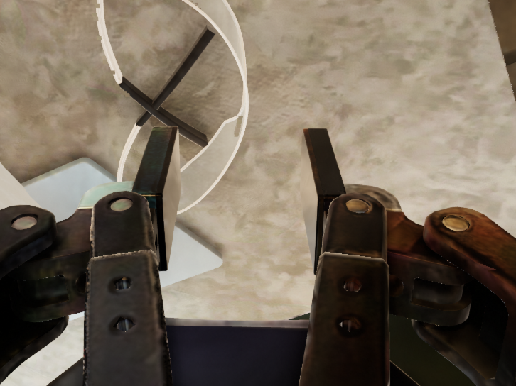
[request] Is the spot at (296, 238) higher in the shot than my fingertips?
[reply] No.
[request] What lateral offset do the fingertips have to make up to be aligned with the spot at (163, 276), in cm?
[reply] 4.9 centimeters to the left.
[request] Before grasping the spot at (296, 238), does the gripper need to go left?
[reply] No.
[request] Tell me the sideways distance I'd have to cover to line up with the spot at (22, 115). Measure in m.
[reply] 0.113 meters to the left.
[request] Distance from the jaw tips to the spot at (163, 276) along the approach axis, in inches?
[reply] ~6.2 inches.
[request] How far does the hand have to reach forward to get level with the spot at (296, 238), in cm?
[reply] ~16.1 centimeters.
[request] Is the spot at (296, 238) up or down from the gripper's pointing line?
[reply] Down.
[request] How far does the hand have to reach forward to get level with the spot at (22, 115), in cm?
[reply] ~13.7 centimeters.
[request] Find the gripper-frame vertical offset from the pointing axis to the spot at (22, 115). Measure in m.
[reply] 0.050 meters down.
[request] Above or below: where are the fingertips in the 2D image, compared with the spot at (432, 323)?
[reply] Above.
